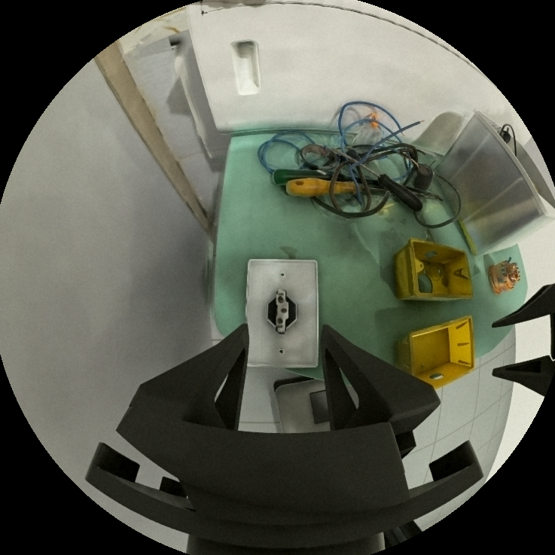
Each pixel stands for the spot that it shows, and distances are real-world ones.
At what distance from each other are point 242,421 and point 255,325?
939mm

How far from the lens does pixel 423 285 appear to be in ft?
0.711

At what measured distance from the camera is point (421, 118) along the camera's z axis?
193 mm

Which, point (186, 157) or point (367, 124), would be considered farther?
point (186, 157)

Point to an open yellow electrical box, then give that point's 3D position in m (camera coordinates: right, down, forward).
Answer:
[445, 290], at (0.237, 0.017, 0.211)

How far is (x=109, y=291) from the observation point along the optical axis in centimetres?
31.7

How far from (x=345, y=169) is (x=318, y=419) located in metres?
0.831

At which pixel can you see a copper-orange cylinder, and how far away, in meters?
(498, 274), 0.189 meters

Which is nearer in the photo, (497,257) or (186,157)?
(497,257)

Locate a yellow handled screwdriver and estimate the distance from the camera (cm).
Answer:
(304, 186), 22.9 cm

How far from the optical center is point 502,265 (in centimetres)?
18.4

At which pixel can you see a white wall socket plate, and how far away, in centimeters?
(288,324), 19.5 centimeters

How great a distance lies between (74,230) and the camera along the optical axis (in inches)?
8.56

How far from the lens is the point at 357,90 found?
0.176m

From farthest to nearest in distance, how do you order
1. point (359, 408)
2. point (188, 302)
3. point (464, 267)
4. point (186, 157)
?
point (188, 302) → point (186, 157) → point (464, 267) → point (359, 408)

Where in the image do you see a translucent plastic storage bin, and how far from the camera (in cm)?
[486, 194], 15.8 cm

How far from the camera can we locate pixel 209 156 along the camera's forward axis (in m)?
0.602

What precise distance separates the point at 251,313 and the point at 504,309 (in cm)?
46.2

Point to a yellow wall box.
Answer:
(450, 354)

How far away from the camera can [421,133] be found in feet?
0.734

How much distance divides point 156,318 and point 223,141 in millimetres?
597

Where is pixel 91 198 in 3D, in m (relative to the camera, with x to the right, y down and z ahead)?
(-0.365, -0.156, 0.248)

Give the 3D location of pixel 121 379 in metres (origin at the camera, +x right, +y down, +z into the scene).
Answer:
(-0.344, 0.224, 0.304)
